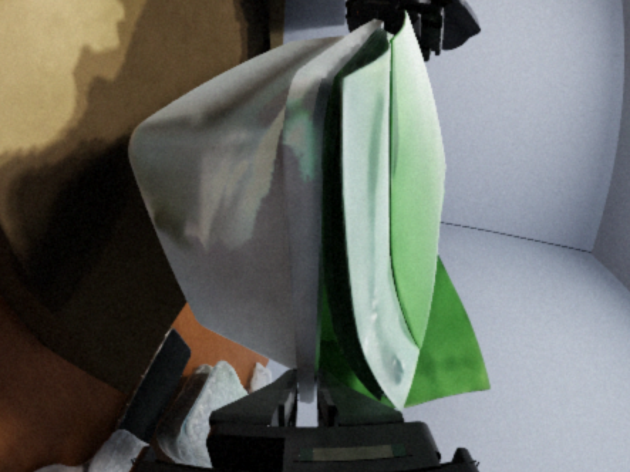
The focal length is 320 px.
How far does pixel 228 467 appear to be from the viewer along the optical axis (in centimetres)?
8.3

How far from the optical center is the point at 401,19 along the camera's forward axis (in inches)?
10.02

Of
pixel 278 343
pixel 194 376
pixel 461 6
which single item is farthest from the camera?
pixel 194 376

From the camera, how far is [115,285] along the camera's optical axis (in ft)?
0.526

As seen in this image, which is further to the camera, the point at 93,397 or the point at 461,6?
the point at 461,6

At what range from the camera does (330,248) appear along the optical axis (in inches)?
3.72

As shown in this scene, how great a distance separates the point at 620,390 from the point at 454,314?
4.215ft

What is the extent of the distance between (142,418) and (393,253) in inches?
14.73

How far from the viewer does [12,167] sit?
8.9cm

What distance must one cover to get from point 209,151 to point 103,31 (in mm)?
112

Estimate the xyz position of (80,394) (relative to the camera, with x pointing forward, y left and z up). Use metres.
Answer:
(0.234, 0.235, -0.153)

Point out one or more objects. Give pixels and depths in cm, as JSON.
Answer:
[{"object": "green mailer bag", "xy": [400, 262], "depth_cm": 14.7}]

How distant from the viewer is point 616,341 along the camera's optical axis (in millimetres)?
990

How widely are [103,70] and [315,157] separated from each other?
0.141 m

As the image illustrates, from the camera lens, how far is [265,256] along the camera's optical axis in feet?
0.375

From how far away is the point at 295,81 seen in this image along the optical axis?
64 mm

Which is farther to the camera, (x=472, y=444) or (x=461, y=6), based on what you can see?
(x=472, y=444)

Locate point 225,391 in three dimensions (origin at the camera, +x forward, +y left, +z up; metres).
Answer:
(0.371, 0.116, -0.200)
